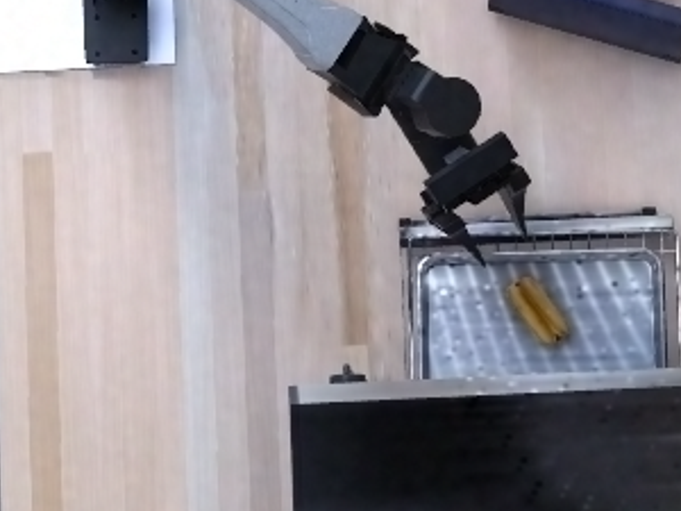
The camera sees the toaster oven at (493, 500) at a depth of 311 cm.
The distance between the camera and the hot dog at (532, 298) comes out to 324 cm.
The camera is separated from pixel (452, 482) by 311 cm.
